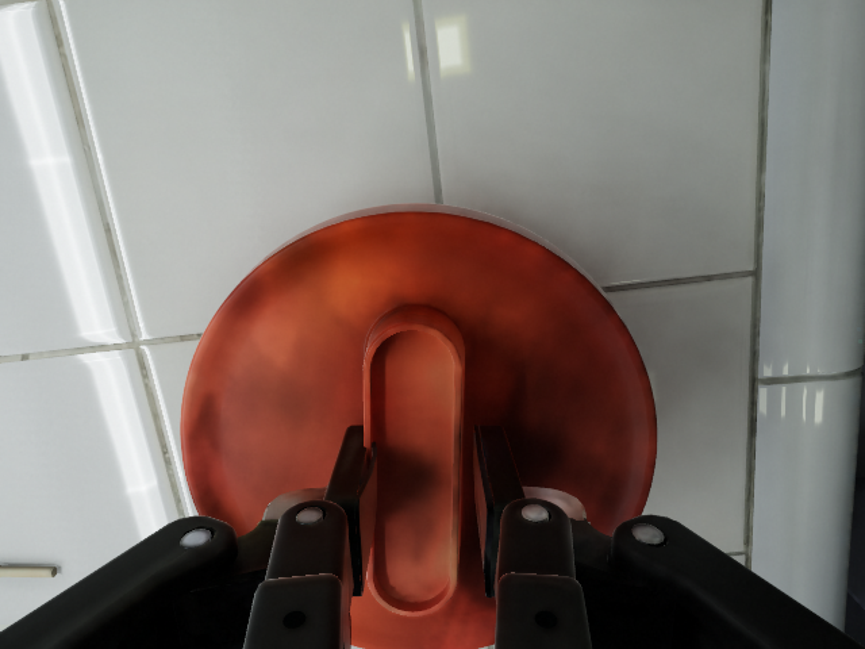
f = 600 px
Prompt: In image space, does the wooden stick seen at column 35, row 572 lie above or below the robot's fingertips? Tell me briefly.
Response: The wooden stick seen at column 35, row 572 appears below the robot's fingertips in the 2D image.

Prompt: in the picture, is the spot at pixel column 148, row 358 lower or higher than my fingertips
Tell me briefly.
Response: In the picture, the spot at pixel column 148, row 358 appears higher than the fingertips.

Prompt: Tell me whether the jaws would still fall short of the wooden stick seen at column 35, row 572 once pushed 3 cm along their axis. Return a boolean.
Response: true

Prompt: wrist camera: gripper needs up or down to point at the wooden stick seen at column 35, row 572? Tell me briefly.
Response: Down, as the camera sees it.

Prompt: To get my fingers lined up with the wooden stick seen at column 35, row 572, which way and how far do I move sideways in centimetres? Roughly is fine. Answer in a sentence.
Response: My estimate is 15 cm left.

